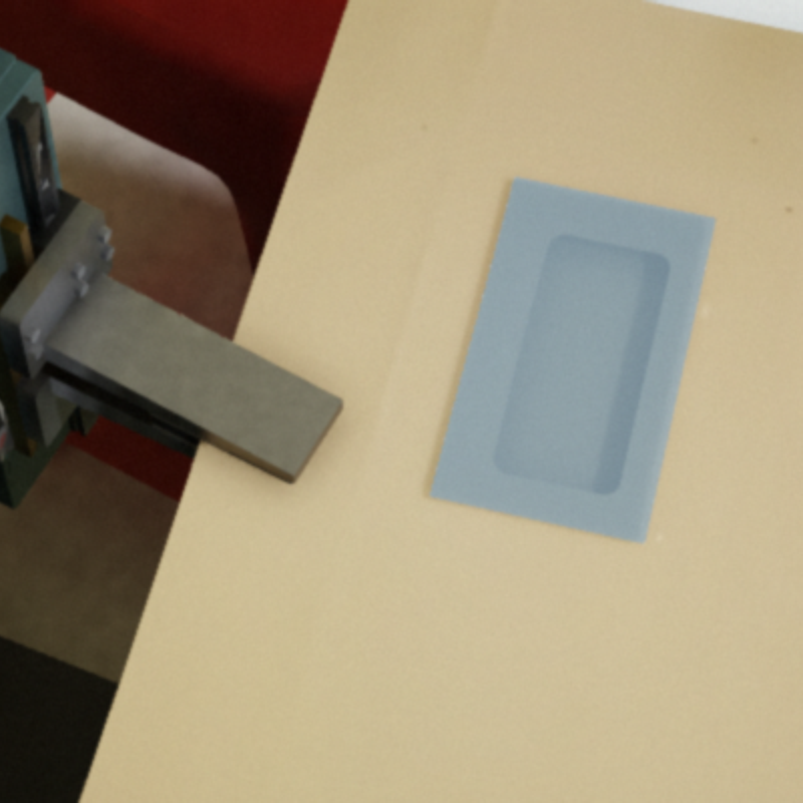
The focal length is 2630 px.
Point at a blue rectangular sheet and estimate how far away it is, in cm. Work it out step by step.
Pixel: (559, 340)
Opposite edges: (471, 335), (680, 381)
Size in pixels = sqrt((680 - 471)^2 + (381 - 335)^2) = 214 px
Actual size: about 5.2 cm
Distance = focal length * actual size / size in pixels = 2630 * 5.2 / 214 = 63.9 cm
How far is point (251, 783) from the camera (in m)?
0.595
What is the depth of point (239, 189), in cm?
113.2
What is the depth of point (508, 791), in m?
0.594
